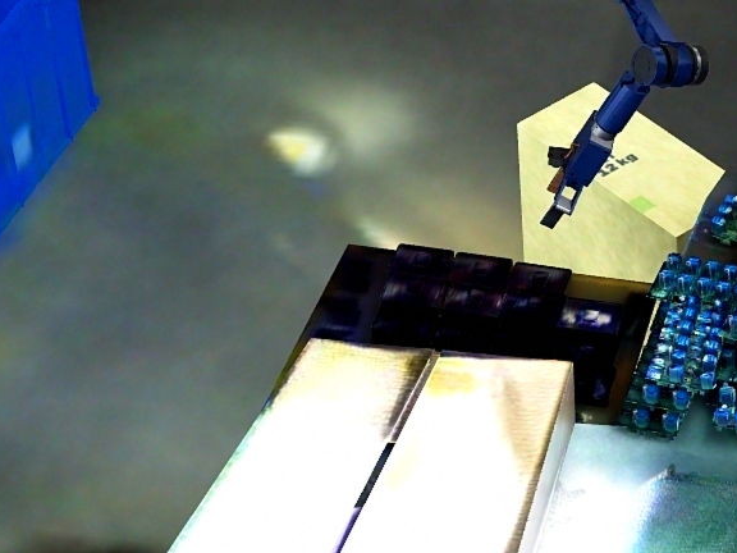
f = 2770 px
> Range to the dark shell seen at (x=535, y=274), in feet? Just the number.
14.5
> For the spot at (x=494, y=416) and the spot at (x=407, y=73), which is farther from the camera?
spot at (x=407, y=73)
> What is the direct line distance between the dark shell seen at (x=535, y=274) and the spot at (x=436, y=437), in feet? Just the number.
1.6
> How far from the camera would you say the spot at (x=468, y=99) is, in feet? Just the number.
19.7
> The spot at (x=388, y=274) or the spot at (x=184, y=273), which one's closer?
spot at (x=388, y=274)
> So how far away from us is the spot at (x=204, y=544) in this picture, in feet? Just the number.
12.8
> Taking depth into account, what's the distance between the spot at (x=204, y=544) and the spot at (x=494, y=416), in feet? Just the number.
1.5
